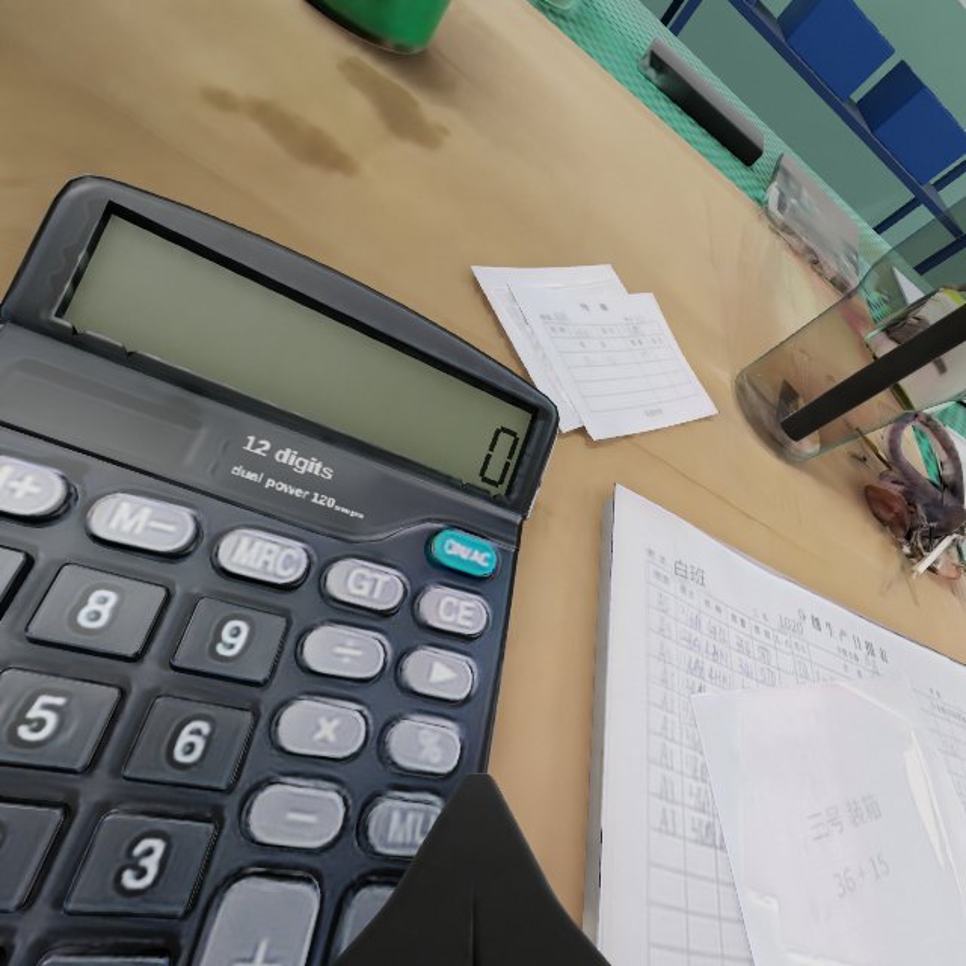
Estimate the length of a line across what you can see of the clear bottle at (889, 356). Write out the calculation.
Physical size ≈ 6.5 cm
Endpoints: (846, 295), (927, 408)
Size in pixels = √((927 − 846)² + (408 − 295)²) = 139 px
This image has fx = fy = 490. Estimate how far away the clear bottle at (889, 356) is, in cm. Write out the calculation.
Distance from the camera = focal length × physical size / size in pixels = 490 × 6.5 / 139 = 22.9 cm
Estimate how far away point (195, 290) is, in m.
0.11
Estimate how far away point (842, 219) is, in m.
0.62
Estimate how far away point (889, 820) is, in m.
0.18
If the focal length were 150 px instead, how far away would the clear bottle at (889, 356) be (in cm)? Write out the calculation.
Distance from the camera = focal length × physical size / size in pixels = 150 × 6.5 / 139 = 7.0 cm
